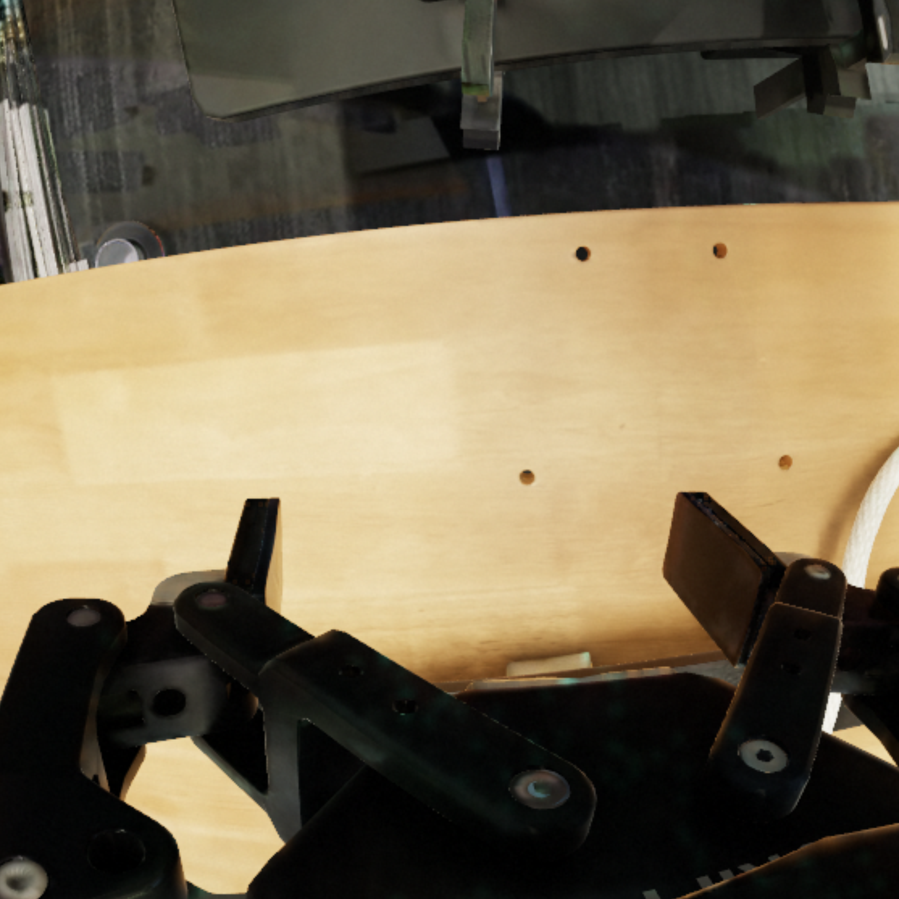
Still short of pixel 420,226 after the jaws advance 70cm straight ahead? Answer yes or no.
No.
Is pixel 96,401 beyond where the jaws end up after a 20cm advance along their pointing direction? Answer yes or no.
Yes.
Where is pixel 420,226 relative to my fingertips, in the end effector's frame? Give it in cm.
Right by 2cm / up by 5cm / forward by 28cm.
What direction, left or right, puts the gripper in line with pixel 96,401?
Left.
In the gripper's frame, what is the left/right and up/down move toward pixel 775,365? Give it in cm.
Right by 23cm / down by 2cm.
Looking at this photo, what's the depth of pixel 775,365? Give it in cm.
39cm.
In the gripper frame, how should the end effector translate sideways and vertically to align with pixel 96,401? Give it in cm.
Left by 18cm / down by 7cm.
